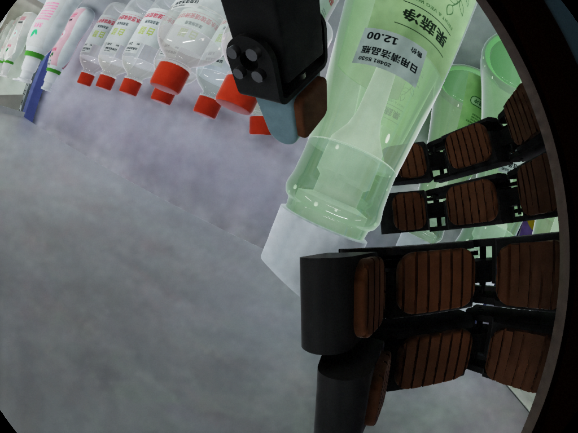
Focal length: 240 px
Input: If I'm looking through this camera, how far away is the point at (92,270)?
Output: around 9.3 cm
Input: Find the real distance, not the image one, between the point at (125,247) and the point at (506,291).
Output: around 18.8 cm
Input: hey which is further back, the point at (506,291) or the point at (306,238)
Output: the point at (306,238)
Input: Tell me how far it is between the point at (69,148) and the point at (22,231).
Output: around 30.1 cm
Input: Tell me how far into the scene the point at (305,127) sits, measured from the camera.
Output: around 7.9 cm
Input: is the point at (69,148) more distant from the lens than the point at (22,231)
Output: yes
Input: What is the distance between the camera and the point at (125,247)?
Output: around 13.0 cm
